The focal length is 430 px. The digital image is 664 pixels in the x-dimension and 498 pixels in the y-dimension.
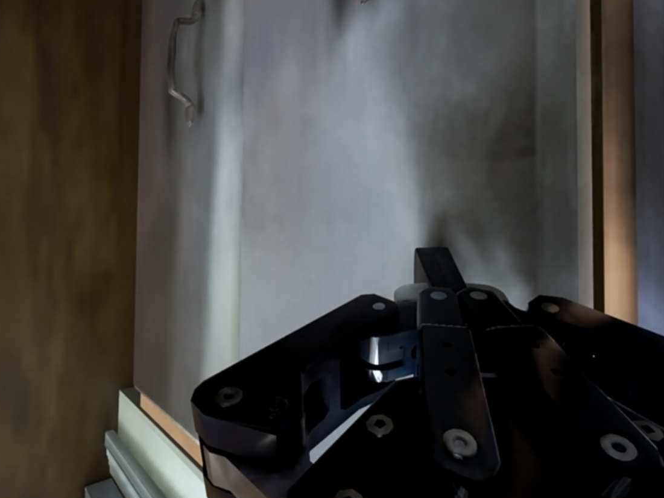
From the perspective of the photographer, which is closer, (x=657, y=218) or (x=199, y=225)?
(x=657, y=218)

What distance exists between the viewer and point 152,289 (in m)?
0.520

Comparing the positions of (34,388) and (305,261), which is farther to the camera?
(34,388)

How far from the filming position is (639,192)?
136 mm

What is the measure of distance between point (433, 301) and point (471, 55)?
102 millimetres

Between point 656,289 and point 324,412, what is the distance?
0.360 feet

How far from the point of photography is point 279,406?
0.272ft

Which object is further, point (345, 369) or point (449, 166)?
point (449, 166)

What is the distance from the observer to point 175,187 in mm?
464

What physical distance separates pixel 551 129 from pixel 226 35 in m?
0.319

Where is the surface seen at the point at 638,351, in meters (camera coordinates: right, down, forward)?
(0.071, 0.023, 0.096)

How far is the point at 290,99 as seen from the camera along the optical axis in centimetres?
25.9

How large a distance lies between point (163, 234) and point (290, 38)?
1.007 feet

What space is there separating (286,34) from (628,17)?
185 mm

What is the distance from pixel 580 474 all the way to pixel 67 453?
77.7 cm

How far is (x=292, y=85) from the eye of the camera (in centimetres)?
25.8

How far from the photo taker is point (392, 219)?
193 mm

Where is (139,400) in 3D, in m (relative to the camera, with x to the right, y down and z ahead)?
(-0.286, 0.223, 0.652)

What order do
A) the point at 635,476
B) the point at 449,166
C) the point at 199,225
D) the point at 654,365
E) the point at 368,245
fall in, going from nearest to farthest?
the point at 635,476
the point at 654,365
the point at 449,166
the point at 368,245
the point at 199,225

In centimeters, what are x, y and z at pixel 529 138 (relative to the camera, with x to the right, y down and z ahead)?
(6.8, -3.8, 14.3)

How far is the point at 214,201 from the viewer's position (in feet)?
1.262

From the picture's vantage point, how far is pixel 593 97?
0.511 meters

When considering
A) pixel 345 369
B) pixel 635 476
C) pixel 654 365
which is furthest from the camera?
pixel 345 369
